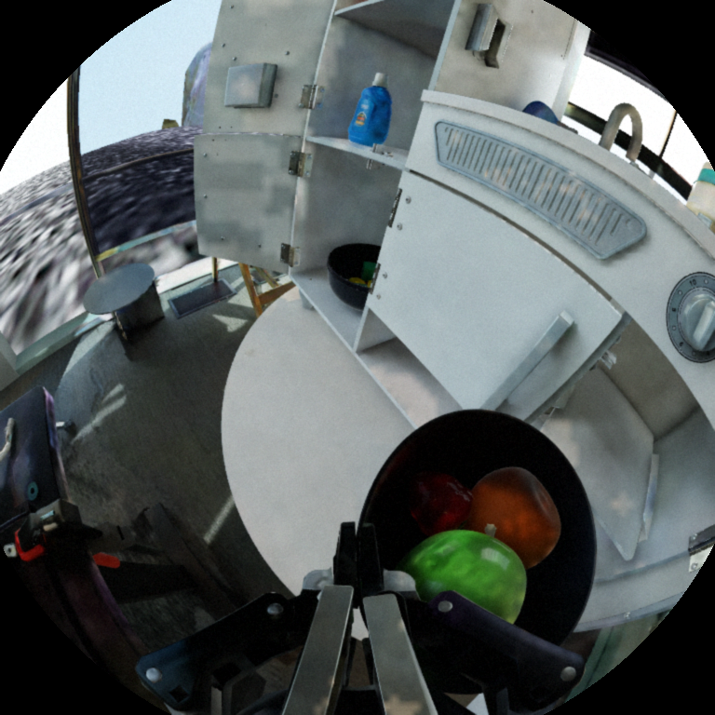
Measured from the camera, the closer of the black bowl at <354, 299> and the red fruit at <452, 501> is the red fruit.
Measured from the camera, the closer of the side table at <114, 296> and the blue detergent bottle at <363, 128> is the blue detergent bottle.
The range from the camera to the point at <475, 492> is 15.1 cm.
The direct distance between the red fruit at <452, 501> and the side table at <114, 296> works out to 158.3 cm.
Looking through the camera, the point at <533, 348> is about 17.2 cm away.
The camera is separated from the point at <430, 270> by 26.0 cm.
